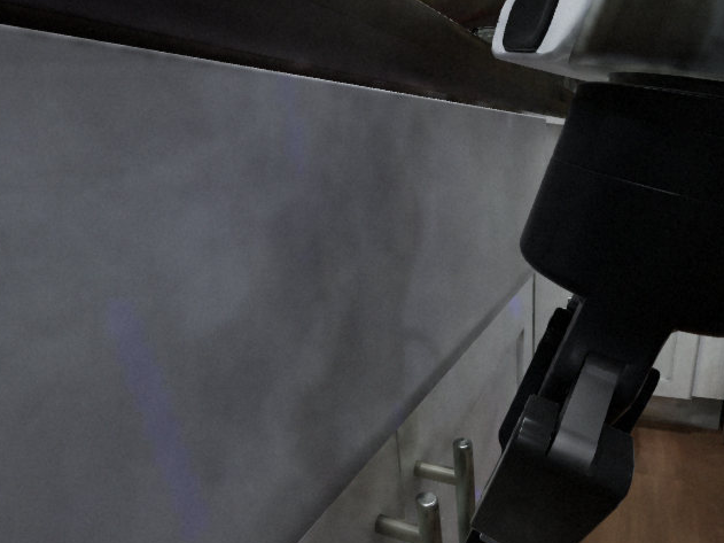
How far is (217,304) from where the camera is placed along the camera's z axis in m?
0.13

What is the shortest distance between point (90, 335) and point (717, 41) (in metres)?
0.14

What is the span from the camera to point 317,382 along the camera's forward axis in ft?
0.58

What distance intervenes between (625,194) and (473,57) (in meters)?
0.24

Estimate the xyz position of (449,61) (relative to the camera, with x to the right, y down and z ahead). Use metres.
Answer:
(0.049, -0.118, 0.296)

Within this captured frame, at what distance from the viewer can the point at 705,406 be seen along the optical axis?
140.5 centimetres

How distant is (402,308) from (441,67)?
14.0cm

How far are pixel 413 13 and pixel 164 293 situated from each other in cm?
19.9

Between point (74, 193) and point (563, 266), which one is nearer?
point (74, 193)

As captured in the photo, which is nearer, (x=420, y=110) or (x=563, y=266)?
(x=563, y=266)

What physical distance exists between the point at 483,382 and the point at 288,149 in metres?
0.31

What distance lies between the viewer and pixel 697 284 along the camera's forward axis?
11.8cm

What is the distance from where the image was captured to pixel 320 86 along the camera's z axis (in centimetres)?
18.0

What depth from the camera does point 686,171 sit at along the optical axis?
0.11m

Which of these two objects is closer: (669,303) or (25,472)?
(25,472)

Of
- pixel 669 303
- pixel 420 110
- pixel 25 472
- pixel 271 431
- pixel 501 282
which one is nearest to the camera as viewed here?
pixel 25 472

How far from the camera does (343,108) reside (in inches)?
7.62

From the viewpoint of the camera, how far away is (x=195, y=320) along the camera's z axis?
0.416ft

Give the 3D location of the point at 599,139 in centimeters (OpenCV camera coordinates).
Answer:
(6.0, -3.2, 12.9)

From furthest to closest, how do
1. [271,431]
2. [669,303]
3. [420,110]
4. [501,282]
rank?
[501,282] → [420,110] → [271,431] → [669,303]

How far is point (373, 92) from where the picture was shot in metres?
0.21

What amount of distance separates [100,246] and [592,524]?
0.14m

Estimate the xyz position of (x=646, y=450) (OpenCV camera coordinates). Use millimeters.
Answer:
(815, 523, 1329)
